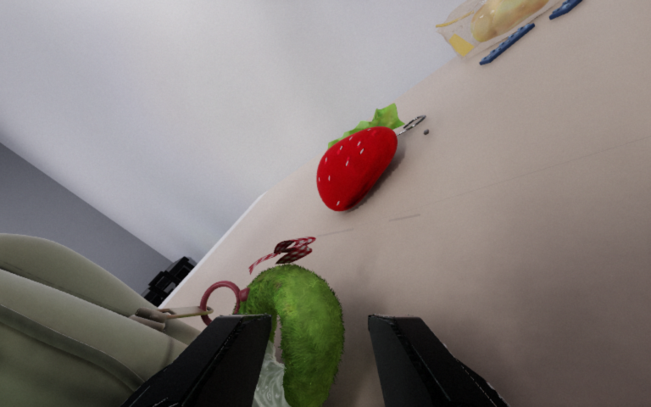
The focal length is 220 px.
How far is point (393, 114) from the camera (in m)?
0.238
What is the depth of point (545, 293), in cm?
7.3
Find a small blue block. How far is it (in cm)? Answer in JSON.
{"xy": [519, 36], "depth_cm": 24.4}
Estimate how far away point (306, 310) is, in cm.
7.6
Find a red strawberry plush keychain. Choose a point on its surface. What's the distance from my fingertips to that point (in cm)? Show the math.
Where the fingertips would meet: at (320, 319), depth ≈ 8.3 cm
Red strawberry plush keychain: at (336, 177), depth ≈ 21.0 cm
Forward = object depth - fingertip depth = 21.0 - 8.3 = 12.7 cm
Right of the fingertips ≈ 1.2 cm
Down from the fingertips ≈ -6.9 cm
Distance = √(forward² + right² + down²) = √(12.7² + 1.2² + (-6.9)²) = 14.5 cm
